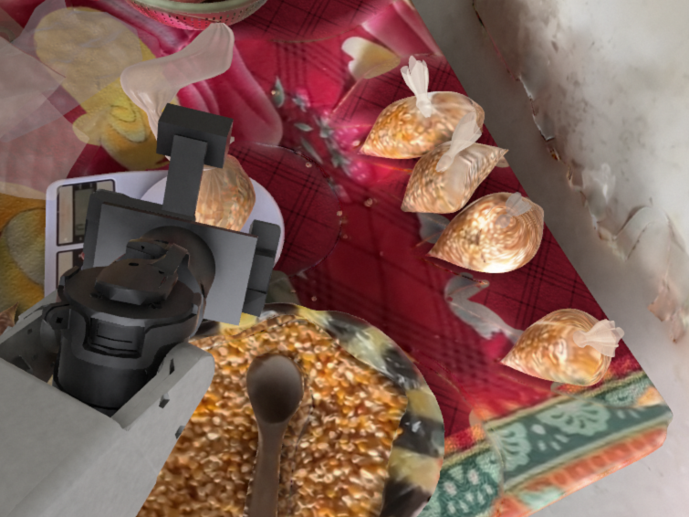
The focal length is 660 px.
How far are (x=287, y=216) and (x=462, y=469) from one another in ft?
0.997

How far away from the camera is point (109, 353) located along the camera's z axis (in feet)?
0.977

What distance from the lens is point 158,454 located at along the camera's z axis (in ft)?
0.998

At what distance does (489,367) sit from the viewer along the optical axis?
65.1cm

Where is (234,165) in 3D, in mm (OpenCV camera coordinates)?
(-95, -80, 572)

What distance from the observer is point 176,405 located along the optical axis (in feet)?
0.996

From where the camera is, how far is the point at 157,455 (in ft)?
0.996

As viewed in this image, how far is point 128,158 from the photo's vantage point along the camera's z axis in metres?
0.693

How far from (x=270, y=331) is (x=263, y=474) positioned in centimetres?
12.6

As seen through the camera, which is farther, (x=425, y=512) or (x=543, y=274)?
(x=543, y=274)

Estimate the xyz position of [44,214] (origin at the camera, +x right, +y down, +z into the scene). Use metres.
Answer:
(-0.293, -0.043, 0.645)

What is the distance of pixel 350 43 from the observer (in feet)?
2.632

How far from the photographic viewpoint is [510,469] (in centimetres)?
60.3

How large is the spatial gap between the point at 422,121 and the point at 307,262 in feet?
0.614

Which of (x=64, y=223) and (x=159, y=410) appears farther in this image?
(x=64, y=223)

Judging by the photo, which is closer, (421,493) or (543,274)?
(421,493)

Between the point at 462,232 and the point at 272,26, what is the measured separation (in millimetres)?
347
